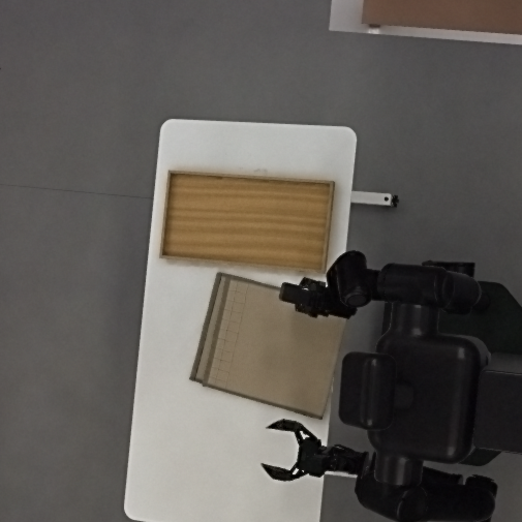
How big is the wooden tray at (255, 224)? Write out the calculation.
Physical size ≈ 47.7 cm
Opposite edges: (168, 213), (325, 227)
Size in pixels = sqrt((325 - 168)^2 + (227 - 213)^2) = 158 px
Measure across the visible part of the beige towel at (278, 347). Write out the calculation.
Physical size ≈ 41.3 cm
Opposite edges: (202, 327), (336, 363)
Size in pixels = sqrt((336 - 202)^2 + (363 - 327)^2) = 139 px
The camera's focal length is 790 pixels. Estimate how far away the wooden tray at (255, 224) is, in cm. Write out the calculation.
Depth = focal length * physical size / size in pixels = 790 * 47.7 / 158 = 238.5 cm
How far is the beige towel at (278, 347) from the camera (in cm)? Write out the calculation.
Depth = focal length * physical size / size in pixels = 790 * 41.3 / 139 = 234.7 cm
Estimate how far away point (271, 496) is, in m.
2.261
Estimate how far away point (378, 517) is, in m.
2.990
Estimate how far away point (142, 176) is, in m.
3.236
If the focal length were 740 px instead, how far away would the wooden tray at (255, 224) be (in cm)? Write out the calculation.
Depth = focal length * physical size / size in pixels = 740 * 47.7 / 158 = 223.4 cm
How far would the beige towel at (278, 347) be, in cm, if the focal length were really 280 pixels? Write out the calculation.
Depth = focal length * physical size / size in pixels = 280 * 41.3 / 139 = 83.2 cm
